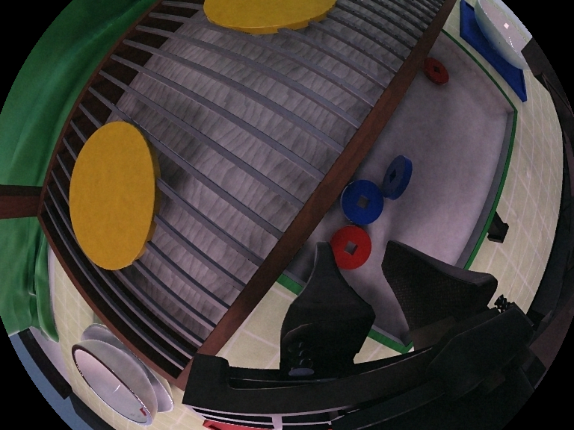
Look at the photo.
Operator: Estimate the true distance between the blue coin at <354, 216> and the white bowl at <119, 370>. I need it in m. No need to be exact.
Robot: 0.23 m
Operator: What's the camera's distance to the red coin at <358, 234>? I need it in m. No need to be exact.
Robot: 0.13 m, roughly.
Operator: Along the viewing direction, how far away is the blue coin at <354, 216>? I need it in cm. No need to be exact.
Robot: It's about 13 cm away.
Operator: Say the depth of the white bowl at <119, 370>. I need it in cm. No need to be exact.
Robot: Its depth is about 10 cm.
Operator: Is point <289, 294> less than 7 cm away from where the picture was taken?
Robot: No
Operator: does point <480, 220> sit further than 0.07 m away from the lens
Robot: Yes
